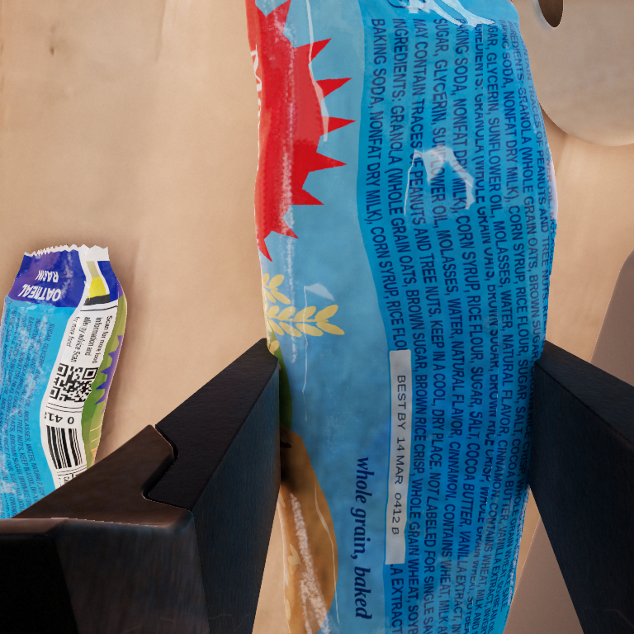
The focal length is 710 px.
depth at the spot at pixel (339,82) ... 86 mm.
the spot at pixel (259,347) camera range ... 105 mm.
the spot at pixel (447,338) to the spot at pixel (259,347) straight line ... 27 mm.
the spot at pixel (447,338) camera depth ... 96 mm.
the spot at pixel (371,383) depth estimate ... 99 mm.
